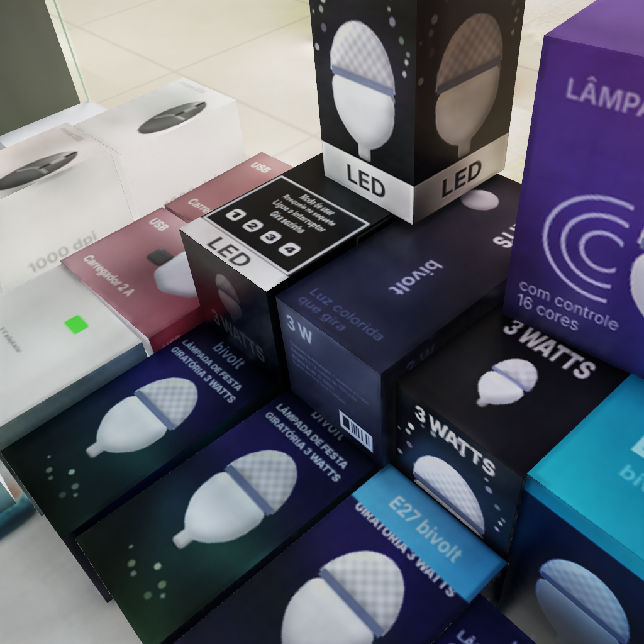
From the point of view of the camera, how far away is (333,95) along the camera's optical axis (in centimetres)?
34.4

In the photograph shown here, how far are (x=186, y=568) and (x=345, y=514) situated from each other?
76 mm

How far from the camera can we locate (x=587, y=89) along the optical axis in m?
0.224

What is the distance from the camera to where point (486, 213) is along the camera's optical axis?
1.168 feet

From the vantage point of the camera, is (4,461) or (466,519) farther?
(4,461)

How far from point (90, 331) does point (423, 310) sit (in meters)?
0.210

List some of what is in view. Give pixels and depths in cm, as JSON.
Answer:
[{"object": "black bulb box", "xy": [236, 293], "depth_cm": 34.6}]

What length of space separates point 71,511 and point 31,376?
3.64 inches

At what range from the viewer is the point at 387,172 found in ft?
1.118

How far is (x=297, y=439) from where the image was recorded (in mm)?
345

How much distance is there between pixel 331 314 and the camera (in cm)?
30.9

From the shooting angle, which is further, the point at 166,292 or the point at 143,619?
the point at 166,292

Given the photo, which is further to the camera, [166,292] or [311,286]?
[166,292]

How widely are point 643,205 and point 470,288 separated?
95 mm

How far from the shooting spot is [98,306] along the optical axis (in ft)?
1.367

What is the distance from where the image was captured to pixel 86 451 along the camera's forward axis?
1.144ft

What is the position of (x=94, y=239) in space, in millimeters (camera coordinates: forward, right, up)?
(487, -167, 60)

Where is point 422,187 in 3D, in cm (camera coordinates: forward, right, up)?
(33.6, 5.1, 6.8)
